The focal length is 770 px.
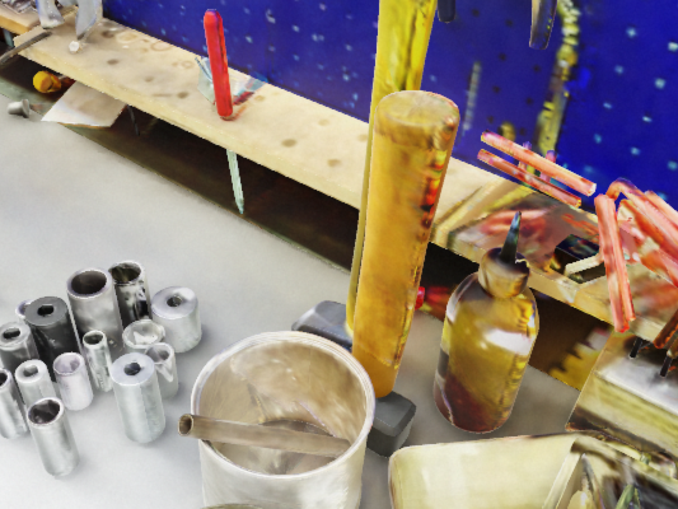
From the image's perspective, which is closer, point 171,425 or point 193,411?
point 193,411

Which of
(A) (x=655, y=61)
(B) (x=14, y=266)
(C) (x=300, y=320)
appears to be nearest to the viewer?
(A) (x=655, y=61)

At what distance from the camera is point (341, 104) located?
0.636m

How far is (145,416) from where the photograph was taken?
0.501 m

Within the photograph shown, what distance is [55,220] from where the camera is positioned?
68.7 centimetres

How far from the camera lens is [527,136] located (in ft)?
1.802

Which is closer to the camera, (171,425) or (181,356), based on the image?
(171,425)

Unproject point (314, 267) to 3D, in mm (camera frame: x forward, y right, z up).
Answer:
(654, -20, -11)

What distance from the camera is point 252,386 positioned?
49.7 centimetres

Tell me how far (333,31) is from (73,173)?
30.2cm

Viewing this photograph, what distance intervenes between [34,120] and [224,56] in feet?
1.038

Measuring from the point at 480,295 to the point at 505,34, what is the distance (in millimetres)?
182

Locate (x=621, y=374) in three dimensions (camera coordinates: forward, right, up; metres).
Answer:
(0.496, 0.183, -0.078)

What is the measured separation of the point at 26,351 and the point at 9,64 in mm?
506

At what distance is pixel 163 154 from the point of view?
767mm

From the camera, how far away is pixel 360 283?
1.486 ft

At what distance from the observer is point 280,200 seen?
72.0cm
